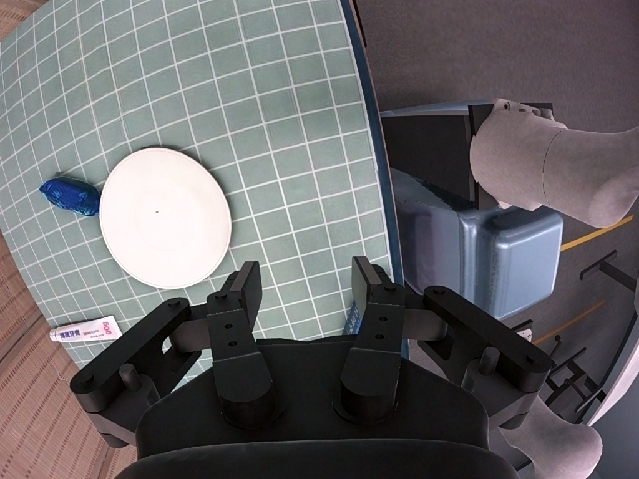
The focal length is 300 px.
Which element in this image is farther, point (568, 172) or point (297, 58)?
point (297, 58)

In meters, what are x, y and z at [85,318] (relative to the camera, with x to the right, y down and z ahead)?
(-0.437, 0.147, 0.421)

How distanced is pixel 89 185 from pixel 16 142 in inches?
7.52

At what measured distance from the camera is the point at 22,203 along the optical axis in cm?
32.5

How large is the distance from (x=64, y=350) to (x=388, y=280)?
1075 mm

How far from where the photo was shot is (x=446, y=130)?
1.487ft

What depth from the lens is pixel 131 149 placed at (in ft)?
1.114

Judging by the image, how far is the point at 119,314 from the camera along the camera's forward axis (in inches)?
16.82

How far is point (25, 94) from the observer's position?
264 mm

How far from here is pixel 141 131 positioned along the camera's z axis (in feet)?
1.095

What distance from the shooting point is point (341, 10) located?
0.312 metres

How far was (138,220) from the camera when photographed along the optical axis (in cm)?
37.6

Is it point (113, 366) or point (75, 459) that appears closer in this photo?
point (113, 366)

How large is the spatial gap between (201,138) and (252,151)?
0.232ft

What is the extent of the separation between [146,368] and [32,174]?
498 millimetres

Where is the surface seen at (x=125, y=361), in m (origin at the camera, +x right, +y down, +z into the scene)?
(-0.056, 0.035, 0.068)

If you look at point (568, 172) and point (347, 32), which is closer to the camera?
point (568, 172)
